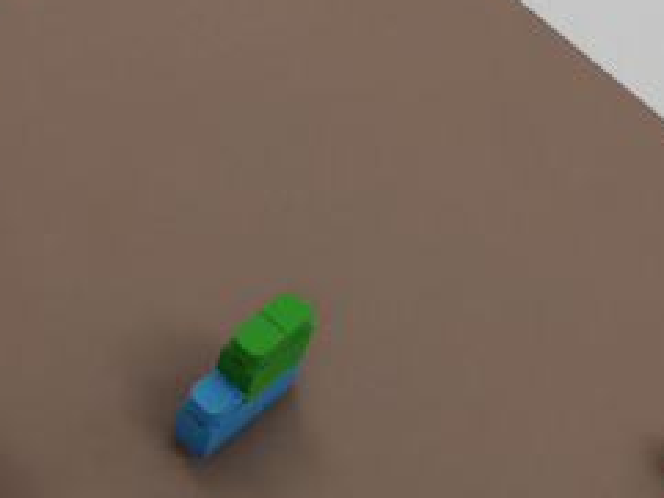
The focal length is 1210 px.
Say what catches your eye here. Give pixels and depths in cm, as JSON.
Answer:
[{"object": "blue block", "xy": [205, 430], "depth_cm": 80.3}]

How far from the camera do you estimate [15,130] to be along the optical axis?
0.963 metres

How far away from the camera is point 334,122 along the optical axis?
104.7cm

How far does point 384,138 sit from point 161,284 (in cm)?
25.4

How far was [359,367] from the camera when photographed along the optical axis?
90.4 cm

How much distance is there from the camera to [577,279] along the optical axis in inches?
39.50

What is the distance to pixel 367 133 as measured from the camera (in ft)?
3.439

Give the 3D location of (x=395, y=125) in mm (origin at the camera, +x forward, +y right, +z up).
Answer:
(1062, 56, 109)

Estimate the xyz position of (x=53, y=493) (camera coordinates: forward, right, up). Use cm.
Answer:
(79.4, -18.0, -15.9)

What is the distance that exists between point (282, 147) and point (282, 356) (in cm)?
26.0

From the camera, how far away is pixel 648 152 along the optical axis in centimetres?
111.6

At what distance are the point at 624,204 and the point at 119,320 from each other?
18.19 inches

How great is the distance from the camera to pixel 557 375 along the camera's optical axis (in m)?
0.940

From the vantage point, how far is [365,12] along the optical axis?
3.742 ft

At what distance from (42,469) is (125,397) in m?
0.076
